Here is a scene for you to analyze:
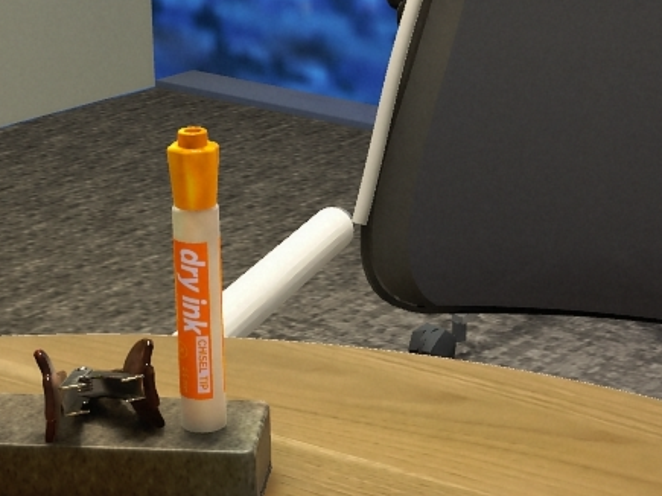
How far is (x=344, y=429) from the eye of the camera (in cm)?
79.4

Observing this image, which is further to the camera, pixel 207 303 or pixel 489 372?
pixel 489 372

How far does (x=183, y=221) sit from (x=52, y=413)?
0.089 metres

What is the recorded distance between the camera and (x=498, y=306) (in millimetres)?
1203

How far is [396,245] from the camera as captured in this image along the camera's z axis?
119.9 centimetres

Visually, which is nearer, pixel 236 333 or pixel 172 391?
pixel 172 391

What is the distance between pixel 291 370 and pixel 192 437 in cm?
14.1

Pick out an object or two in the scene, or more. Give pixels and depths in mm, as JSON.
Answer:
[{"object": "orange marker", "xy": [192, 279], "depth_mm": 706}]

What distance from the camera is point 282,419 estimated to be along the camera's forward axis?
31.70 inches

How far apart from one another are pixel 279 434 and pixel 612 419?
0.468 ft

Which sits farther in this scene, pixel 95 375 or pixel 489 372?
pixel 489 372

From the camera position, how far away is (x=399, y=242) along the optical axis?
119.9 centimetres

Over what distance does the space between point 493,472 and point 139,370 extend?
14.8cm

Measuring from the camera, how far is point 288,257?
1.115m

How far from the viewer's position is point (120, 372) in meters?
0.739

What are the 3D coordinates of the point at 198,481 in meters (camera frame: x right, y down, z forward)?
(-0.050, 0.089, 0.714)

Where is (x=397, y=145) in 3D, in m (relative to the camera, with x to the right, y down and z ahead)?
(0.043, -0.066, 1.197)

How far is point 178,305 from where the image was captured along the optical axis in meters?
0.713
